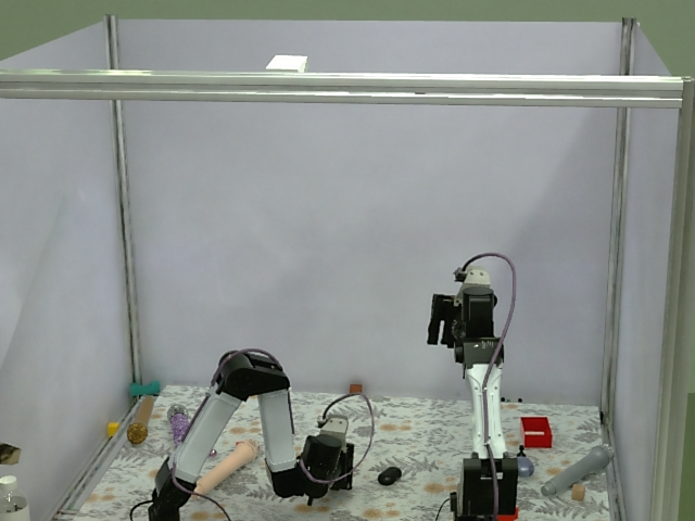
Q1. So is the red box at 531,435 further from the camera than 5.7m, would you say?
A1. No

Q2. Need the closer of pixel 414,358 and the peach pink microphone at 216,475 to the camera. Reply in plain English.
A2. Depth-wise, of pixel 414,358 and the peach pink microphone at 216,475, the nearer is the peach pink microphone at 216,475.

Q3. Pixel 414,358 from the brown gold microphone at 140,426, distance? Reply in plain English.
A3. The actual distance between pixel 414,358 and the brown gold microphone at 140,426 is close to 0.71m.

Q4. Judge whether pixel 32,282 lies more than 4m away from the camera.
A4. No

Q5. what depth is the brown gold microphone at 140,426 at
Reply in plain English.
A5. The brown gold microphone at 140,426 sits 2.91m from the camera.

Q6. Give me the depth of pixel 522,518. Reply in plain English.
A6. Relative to the camera, pixel 522,518 sits at a depth of 2.58m.

